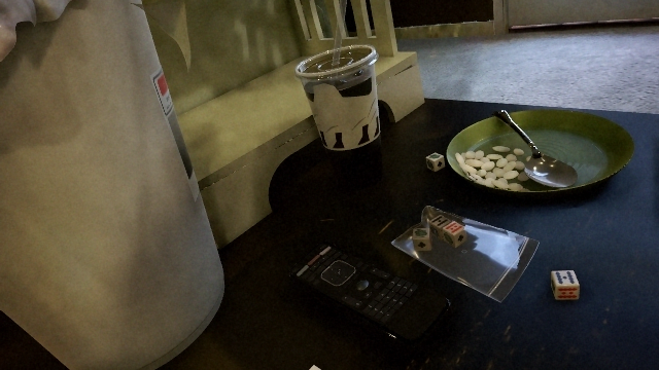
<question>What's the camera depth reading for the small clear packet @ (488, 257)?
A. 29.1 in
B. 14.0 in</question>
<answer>B</answer>
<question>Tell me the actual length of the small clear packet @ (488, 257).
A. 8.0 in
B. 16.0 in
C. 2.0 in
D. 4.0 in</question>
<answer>D</answer>
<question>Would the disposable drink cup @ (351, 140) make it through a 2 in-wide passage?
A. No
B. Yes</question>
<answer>A</answer>
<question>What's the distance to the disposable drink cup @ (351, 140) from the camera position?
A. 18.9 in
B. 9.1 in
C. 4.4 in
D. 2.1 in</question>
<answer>A</answer>
